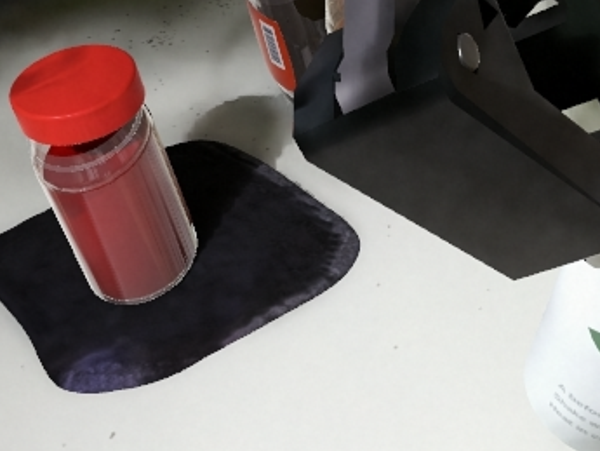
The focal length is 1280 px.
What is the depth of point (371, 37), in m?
0.17
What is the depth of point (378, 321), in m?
0.68
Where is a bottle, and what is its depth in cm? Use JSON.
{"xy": [136, 190], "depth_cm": 65.2}
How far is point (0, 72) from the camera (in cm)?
89.5
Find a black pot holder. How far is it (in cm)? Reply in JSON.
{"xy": [300, 241], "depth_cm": 72.0}
